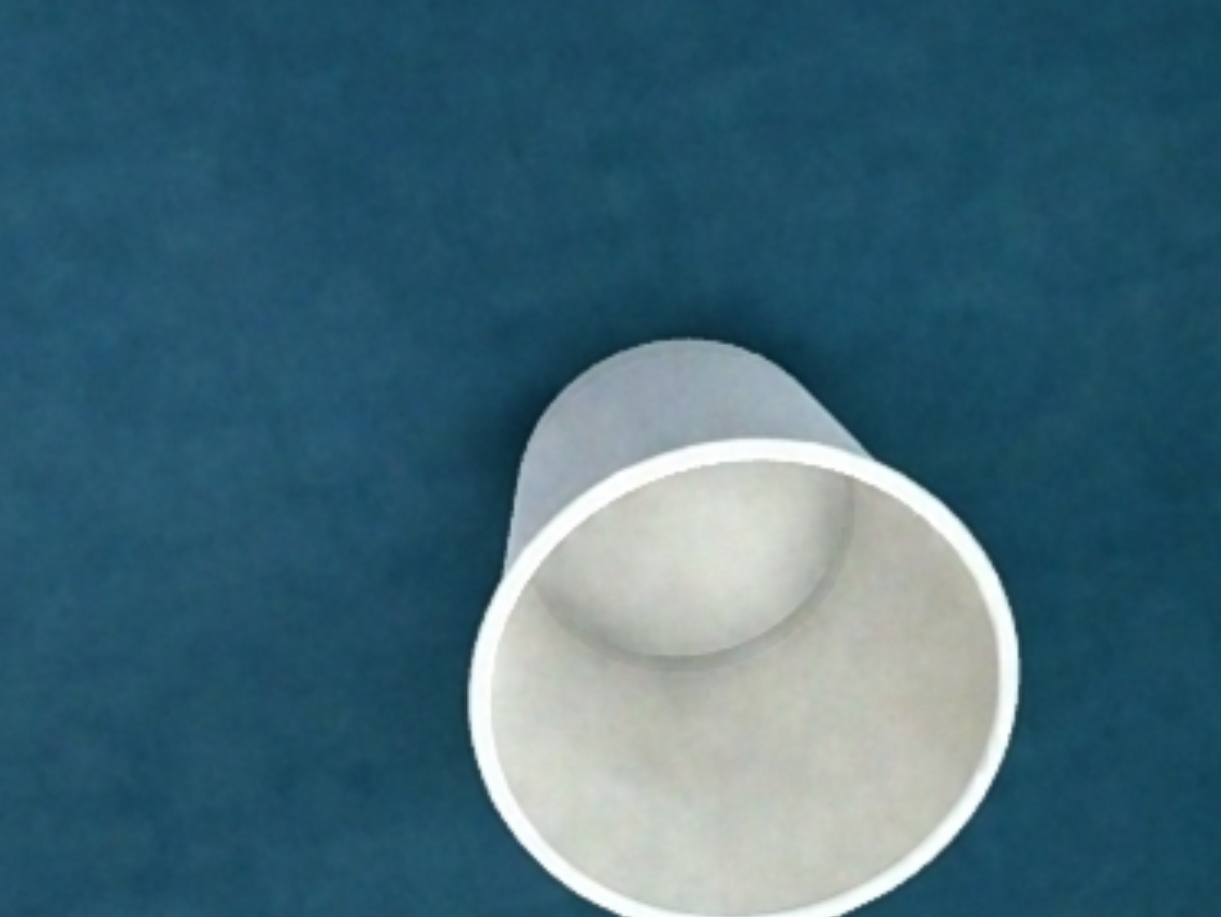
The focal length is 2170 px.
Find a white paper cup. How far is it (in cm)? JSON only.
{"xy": [702, 673], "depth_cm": 36.7}
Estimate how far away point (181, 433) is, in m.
0.364
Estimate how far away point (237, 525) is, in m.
0.371
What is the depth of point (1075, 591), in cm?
37.3
